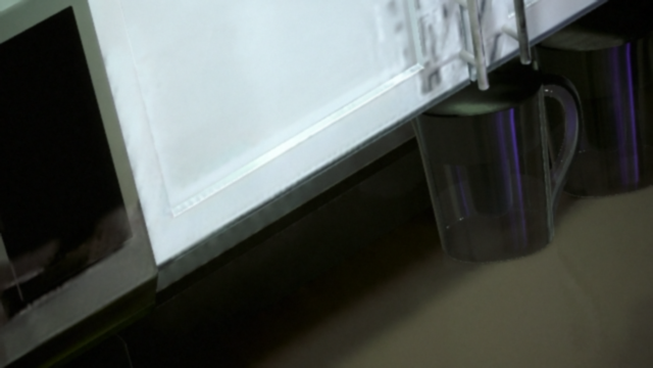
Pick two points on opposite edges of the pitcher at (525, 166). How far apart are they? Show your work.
True size: about 18.9 cm
Endpoints: (429, 191), (578, 154)
Size in pixels = sqrt((578 - 429)^2 + (191 - 154)^2) = 154 px
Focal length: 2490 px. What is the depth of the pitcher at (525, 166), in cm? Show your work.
Distance from the camera = focal length * true size / size in pixels = 2490 * 18.9 / 154 = 305.6 cm
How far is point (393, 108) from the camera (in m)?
2.64
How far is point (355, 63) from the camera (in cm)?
258.6
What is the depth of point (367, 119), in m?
2.62
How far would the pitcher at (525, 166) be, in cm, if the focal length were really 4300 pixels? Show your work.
Distance from the camera = focal length * true size / size in pixels = 4300 * 18.9 / 154 = 527.7 cm
